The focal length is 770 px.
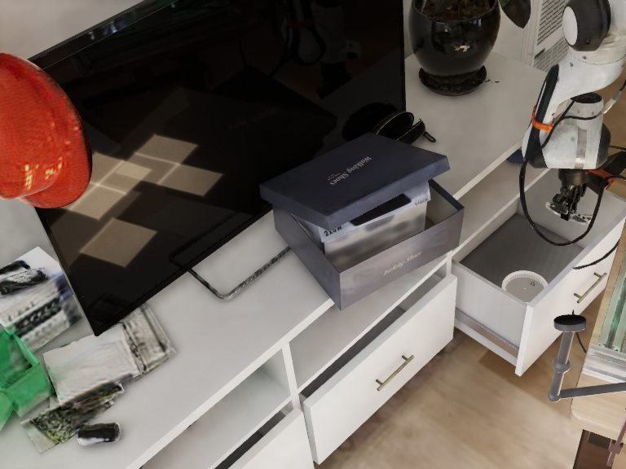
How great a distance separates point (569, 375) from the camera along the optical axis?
6.954 feet

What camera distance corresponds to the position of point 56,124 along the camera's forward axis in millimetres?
1169

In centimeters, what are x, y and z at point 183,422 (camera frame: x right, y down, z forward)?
(-23.8, 34.7, 142.3)

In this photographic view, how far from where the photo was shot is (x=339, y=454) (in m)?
2.014

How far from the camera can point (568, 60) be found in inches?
60.53

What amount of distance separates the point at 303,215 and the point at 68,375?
0.555m

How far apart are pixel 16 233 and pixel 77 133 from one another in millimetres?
477

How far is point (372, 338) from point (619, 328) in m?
0.896

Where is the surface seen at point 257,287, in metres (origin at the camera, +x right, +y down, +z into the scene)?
(-0.118, 0.111, 1.633)

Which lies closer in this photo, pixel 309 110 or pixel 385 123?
pixel 309 110

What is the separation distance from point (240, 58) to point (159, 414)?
0.689 meters

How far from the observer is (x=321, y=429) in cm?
178.2

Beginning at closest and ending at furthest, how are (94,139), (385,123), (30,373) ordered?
1. (94,139)
2. (30,373)
3. (385,123)

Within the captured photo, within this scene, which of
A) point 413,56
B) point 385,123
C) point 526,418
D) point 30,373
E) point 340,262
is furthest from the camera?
point 413,56

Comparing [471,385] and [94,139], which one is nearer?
[94,139]

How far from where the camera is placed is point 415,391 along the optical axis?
2.129 meters

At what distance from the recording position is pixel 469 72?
6.559 feet

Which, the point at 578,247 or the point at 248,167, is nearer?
the point at 248,167

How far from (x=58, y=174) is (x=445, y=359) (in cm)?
133.3

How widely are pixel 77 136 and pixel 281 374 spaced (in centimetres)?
71.0

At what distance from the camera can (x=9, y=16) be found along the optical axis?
1.341m

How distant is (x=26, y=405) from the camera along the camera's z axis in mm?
1440

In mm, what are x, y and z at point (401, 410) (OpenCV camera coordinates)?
(240, 478, 2089)
